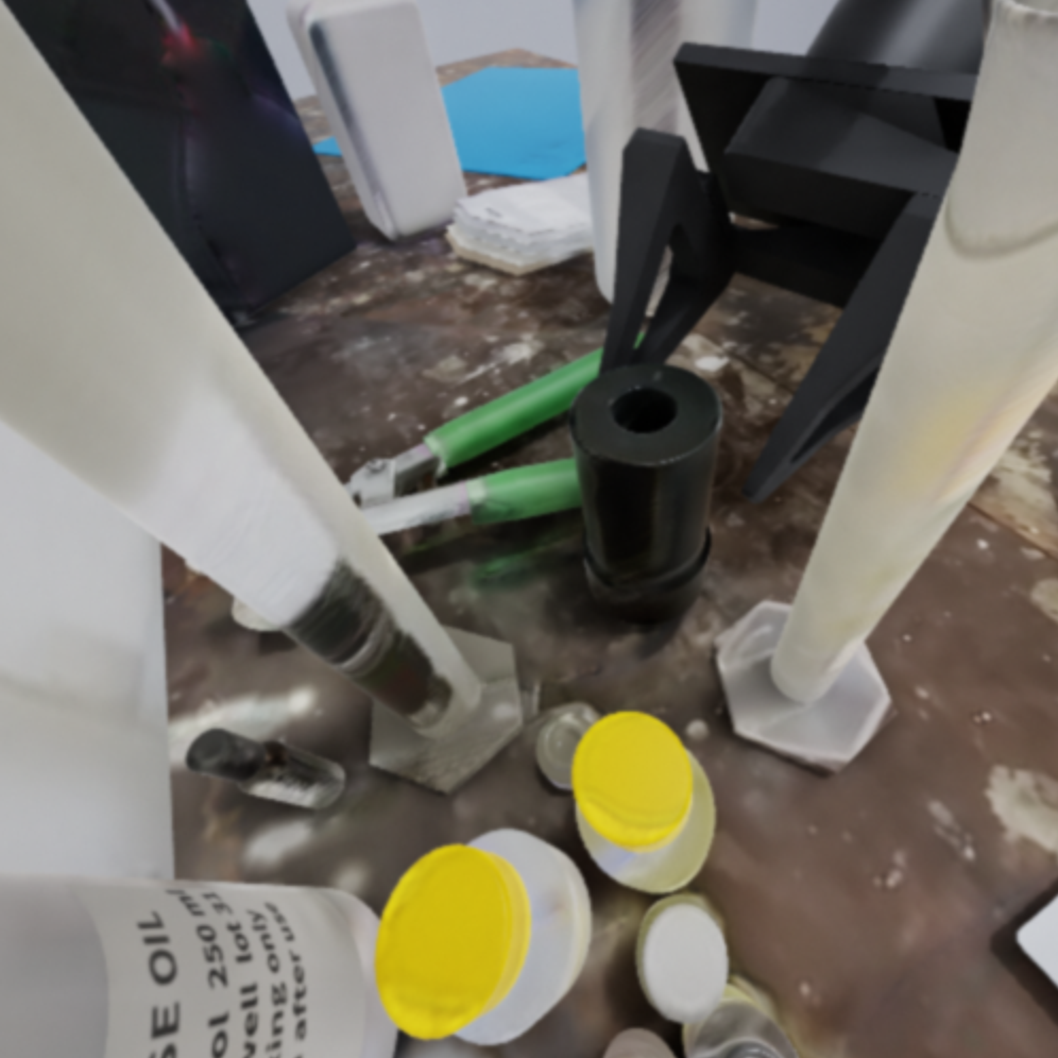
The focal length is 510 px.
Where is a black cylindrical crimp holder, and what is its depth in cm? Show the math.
Location: (657, 515)
Edge pixels: (579, 493), (711, 493)
Apparent size = 711 - 579 = 132 px
Physical size ~ 3.5 cm
Distance from the camera = focal length * physical size / apparent size = 510 * 3.5 / 132 = 13.5 cm
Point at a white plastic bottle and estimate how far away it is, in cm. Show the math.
Location: (404, 179)
Edge pixels: (329, 124), (437, 79)
Apparent size = sqrt((437 - 329)**2 + (124 - 79)**2) = 117 px
Physical size ~ 8.2 cm
Distance from the camera = focal length * physical size / apparent size = 510 * 8.2 / 117 = 35.7 cm
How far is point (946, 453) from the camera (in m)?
0.067
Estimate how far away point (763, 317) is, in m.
0.286
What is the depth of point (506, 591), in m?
0.189
